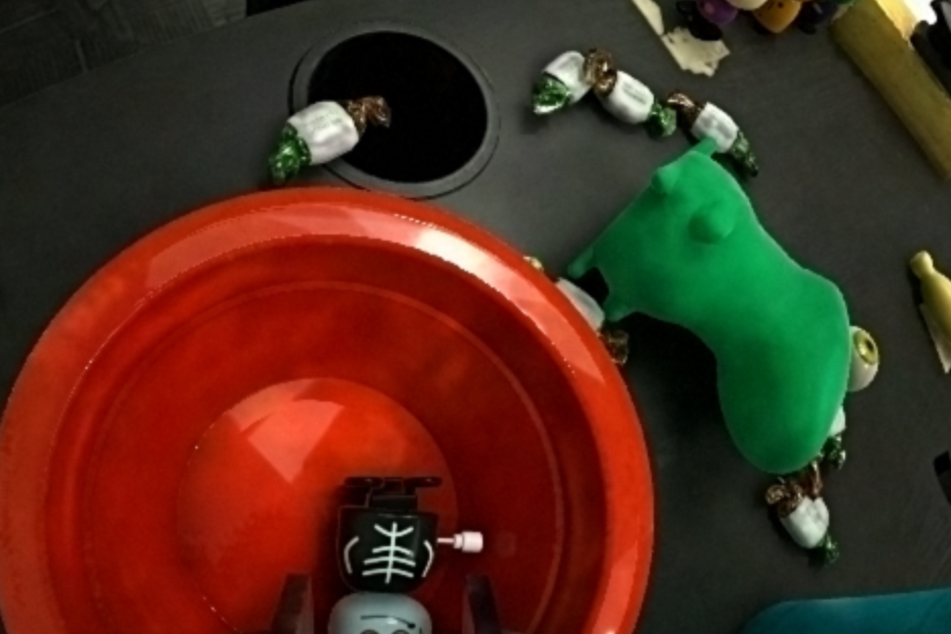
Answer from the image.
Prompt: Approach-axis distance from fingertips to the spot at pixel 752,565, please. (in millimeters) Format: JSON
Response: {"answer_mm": 49}

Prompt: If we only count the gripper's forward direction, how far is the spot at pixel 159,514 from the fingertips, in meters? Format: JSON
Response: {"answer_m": 0.009}

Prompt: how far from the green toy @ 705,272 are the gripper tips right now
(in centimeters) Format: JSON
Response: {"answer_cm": 14.3}

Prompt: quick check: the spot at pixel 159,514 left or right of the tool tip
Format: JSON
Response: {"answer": "left"}

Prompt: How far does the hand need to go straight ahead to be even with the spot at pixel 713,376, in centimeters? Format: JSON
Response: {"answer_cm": 7.8}

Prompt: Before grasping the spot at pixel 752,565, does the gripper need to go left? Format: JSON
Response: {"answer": false}

